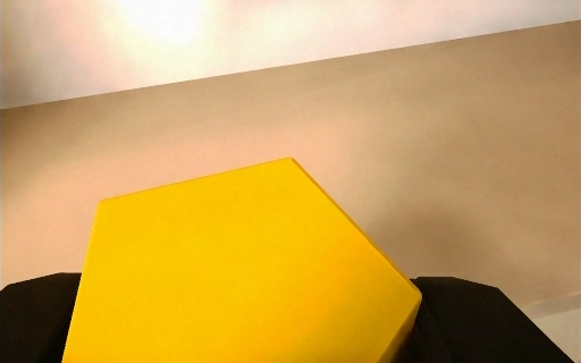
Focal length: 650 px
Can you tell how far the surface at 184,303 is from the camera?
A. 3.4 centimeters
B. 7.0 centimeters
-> B
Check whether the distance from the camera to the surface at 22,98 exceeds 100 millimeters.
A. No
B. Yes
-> B
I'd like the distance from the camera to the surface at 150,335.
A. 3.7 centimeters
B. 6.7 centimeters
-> B
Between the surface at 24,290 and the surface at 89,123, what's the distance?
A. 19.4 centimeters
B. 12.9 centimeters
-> B
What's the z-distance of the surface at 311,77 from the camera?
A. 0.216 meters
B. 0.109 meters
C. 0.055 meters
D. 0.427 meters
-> A
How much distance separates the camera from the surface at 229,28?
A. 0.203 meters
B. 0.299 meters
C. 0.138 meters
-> A
